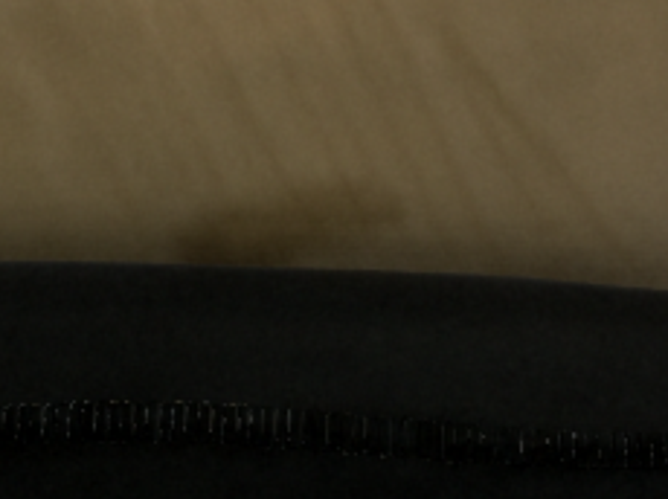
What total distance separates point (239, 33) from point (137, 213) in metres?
0.024

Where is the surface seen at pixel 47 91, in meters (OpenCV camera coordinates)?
(-0.033, -0.018, 0.180)

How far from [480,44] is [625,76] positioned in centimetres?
1.7

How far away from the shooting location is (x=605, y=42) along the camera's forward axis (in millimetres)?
180

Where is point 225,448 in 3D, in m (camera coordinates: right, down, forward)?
(-0.011, 0.020, 0.155)

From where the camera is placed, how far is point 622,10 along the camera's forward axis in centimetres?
18.0

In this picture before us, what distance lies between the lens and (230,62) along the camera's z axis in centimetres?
18.0

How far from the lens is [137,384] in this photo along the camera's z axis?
15.7 cm

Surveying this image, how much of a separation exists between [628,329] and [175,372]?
47mm

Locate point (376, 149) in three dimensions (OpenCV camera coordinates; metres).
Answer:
(0.005, -0.012, 0.180)

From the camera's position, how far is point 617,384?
156mm

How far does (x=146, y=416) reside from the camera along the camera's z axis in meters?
0.157

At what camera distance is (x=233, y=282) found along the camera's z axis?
6.45 inches

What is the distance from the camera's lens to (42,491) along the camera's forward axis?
155 millimetres

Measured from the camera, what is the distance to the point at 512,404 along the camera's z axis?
0.156 meters
